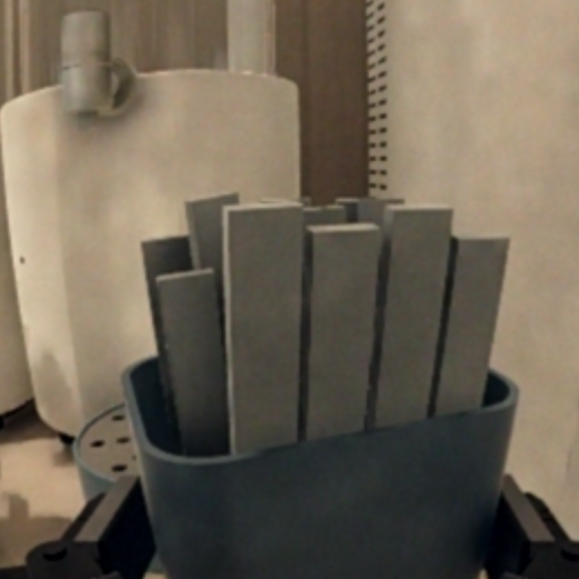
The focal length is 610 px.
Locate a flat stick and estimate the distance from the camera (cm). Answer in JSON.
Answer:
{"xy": [405, 394], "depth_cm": 10.4}

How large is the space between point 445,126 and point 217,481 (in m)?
0.286

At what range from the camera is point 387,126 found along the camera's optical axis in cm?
44.2

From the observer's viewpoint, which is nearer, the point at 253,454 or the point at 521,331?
the point at 253,454

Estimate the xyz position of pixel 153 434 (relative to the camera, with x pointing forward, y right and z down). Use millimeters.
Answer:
(145, -34, 35)

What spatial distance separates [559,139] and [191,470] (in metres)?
0.193

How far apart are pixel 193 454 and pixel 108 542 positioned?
0.026 metres

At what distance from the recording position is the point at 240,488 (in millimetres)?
96

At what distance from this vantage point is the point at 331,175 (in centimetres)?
72.6

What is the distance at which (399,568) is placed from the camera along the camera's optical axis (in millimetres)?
114

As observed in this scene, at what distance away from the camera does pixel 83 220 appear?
0.343 meters

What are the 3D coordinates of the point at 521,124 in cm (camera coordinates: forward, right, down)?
(24.6, 9.7, -7.5)

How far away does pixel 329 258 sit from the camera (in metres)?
0.091

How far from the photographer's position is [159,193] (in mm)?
339

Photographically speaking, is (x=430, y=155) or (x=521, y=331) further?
(x=430, y=155)

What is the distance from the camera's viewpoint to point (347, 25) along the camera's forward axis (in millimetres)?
690

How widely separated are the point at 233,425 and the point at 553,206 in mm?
181

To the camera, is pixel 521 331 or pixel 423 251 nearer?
pixel 423 251
